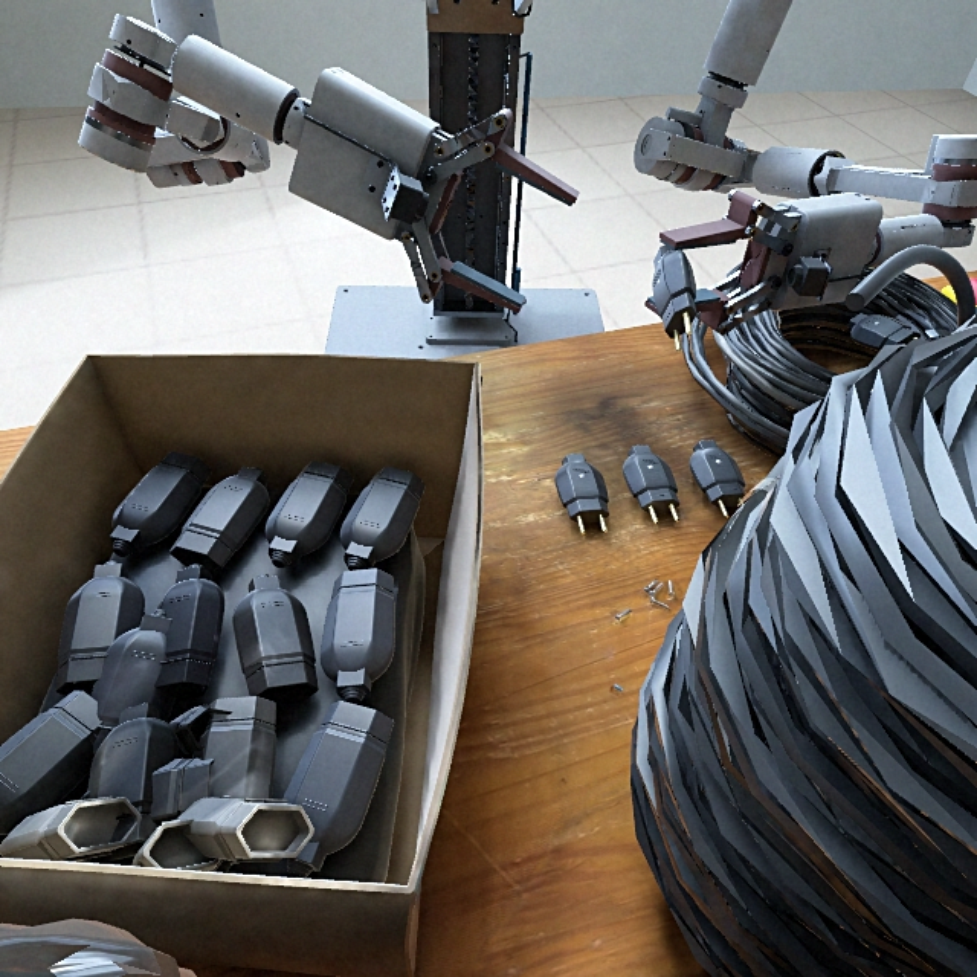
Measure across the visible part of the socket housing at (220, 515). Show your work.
Actual span ≈ 4.3 cm
Edges: (201, 501), (248, 536)
Apparent span = sqrt((248 - 201)^2 + (536 - 501)^2) = 59 px
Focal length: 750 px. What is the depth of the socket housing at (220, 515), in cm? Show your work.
Depth = focal length * actual span / apparent span = 750 * 4.3 / 59 = 54.7 cm
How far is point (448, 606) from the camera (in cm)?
51.7
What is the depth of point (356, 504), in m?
0.538
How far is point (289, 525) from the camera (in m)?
0.514
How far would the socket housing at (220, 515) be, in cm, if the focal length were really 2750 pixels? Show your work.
Depth = focal length * actual span / apparent span = 2750 * 4.3 / 59 = 200.4 cm
